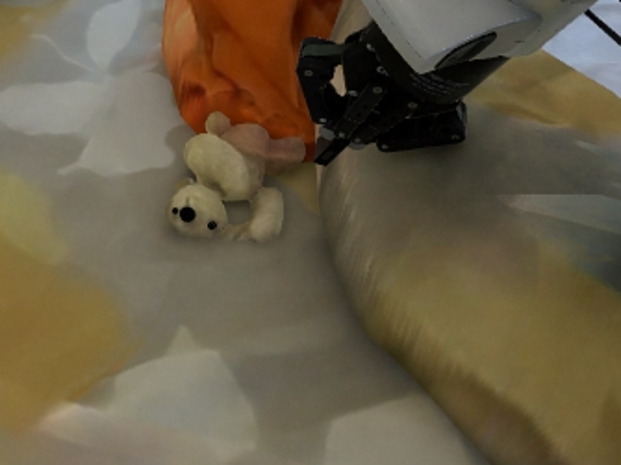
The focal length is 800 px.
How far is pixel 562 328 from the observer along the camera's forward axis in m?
0.468

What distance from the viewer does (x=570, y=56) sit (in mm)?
1001

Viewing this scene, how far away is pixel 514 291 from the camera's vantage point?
1.600ft

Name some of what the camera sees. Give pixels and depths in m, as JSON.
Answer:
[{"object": "cream plush bear", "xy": [214, 158], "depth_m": 0.691}]

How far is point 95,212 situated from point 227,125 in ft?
0.496

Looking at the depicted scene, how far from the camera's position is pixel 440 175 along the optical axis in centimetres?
54.9

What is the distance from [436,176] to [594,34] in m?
0.592

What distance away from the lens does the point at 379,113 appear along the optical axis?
1.805 ft

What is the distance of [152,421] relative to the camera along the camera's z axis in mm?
524

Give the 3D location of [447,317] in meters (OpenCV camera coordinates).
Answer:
(0.084, 0.054, 0.528)

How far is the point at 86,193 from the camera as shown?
699 mm

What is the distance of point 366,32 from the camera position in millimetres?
501

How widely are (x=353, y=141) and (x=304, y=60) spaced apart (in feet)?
0.266

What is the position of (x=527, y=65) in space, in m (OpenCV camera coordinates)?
(0.182, -0.144, 0.736)

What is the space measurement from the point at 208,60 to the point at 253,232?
0.188 metres
